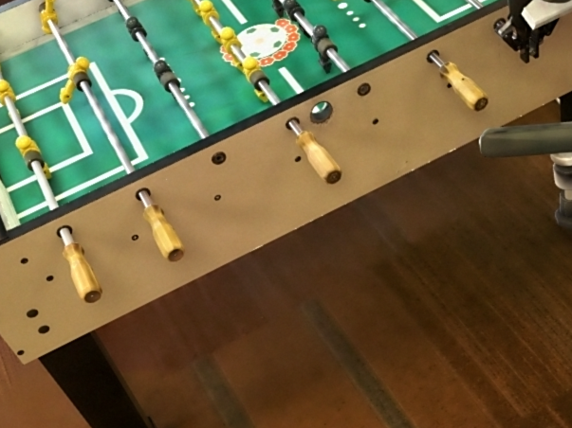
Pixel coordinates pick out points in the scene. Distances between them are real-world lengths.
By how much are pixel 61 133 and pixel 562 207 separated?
4.026 ft

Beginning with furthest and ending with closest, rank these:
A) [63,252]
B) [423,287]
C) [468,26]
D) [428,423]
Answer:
[423,287] > [428,423] > [468,26] > [63,252]

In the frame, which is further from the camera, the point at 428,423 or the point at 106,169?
the point at 428,423

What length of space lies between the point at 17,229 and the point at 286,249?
1.101 metres

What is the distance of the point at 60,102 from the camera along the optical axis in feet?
6.848

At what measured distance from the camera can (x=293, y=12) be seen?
1979 millimetres

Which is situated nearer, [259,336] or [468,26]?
[468,26]

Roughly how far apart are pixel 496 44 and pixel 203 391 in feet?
3.742

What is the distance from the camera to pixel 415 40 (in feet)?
5.873

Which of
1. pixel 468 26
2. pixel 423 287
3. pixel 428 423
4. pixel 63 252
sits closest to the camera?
pixel 63 252

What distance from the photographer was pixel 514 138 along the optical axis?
100.7cm

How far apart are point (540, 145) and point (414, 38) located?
882 mm

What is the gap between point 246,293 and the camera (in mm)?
2599

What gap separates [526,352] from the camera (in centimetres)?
226.7

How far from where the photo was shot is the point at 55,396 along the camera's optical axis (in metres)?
2.507

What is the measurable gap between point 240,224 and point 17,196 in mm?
440

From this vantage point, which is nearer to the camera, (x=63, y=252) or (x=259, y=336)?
(x=63, y=252)

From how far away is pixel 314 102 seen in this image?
1754 mm

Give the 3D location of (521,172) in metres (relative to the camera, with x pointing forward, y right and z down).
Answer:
(2.671, 0.666, -0.118)

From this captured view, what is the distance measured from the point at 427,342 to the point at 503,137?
140.8 centimetres

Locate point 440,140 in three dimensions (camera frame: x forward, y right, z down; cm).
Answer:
(195.5, 31.8, -15.1)

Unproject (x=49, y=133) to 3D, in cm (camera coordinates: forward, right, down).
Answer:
(202.4, -48.6, -16.7)

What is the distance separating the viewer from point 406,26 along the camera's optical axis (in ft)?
6.129
